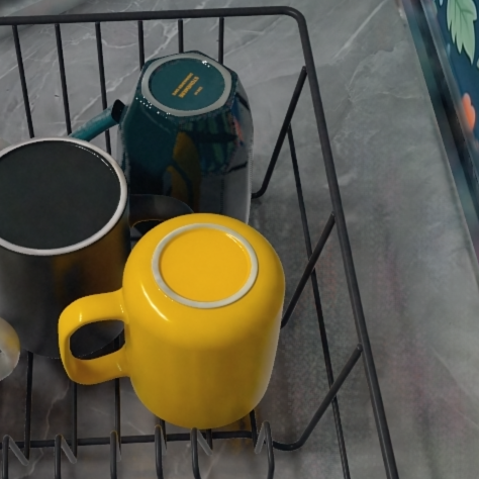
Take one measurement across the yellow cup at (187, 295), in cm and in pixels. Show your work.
Real size ≈ 11.4 cm
Opposite edges: (141, 402), (223, 215)
Size in pixels = √((223 − 141)² + (402 − 215)²) = 204 px
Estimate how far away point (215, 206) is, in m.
0.531
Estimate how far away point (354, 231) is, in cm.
62.4
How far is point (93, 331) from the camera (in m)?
0.520
